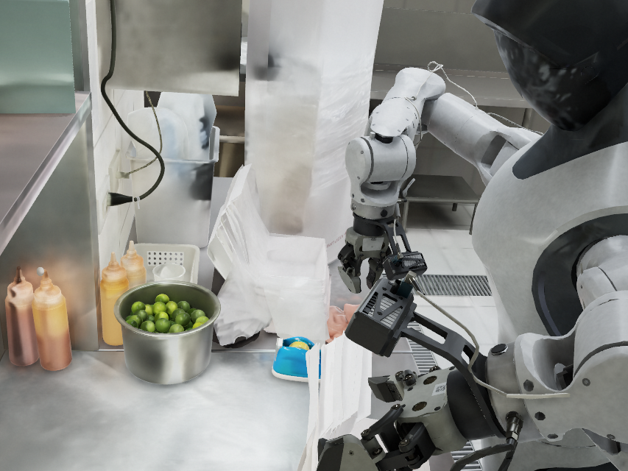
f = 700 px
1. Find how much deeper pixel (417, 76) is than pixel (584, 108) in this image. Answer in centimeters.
Just about 46.8 centimetres.
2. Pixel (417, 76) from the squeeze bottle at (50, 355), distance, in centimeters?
Approximately 85.4 centimetres.
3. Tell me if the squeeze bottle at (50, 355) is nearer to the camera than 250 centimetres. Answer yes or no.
Yes.
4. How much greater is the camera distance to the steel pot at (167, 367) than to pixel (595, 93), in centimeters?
Something like 29.0 centimetres.
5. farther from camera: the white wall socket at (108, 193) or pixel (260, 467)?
The white wall socket at (108, 193) is the farther one.
